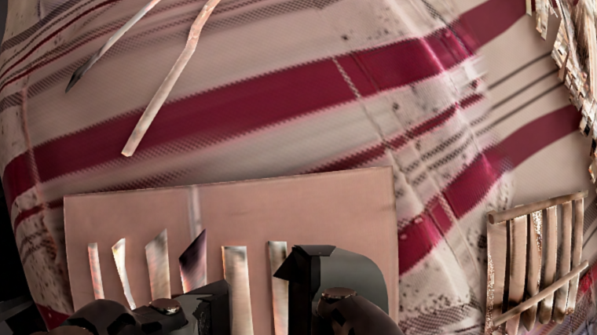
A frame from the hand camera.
### Align with the bent narrow strip at (x=173, y=78): left or right?
left

### Align with the spot at (x=73, y=254): left or right?
left

### Align with the spot at (x=518, y=208): left or right?
right

### Align with the spot at (x=320, y=194): left or right?
right

### In image space from the wrist cam, does the gripper go up or down toward the bent narrow strip at (x=173, y=78)?
up

### Along the approach vector, what's the offset from the TCP to the bent narrow strip at (x=173, y=78) in meters?
0.033 m

